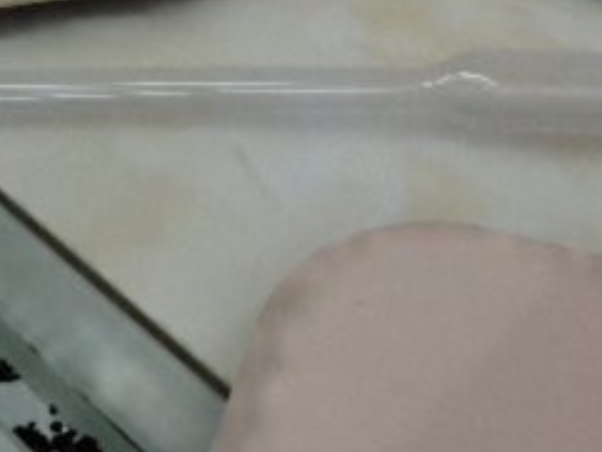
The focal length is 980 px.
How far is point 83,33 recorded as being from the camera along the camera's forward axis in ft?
0.490

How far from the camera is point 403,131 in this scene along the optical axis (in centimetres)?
14.3

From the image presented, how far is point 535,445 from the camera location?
7.1cm

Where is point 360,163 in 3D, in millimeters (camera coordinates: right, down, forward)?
(8, -9, 137)

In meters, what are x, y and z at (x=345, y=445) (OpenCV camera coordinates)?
(0.003, 0.015, 0.069)

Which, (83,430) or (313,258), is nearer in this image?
(313,258)

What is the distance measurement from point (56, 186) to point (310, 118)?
38 millimetres

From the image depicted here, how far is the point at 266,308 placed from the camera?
80 millimetres

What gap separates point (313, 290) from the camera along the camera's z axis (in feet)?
0.257

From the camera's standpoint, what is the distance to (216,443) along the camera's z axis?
7.1 centimetres

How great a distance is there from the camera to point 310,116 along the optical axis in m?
0.142

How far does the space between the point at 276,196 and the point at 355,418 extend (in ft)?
0.206

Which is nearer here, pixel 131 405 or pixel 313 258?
pixel 313 258

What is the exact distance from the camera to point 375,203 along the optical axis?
132mm

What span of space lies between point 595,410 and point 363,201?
6.2 cm

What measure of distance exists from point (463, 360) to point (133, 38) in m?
0.092

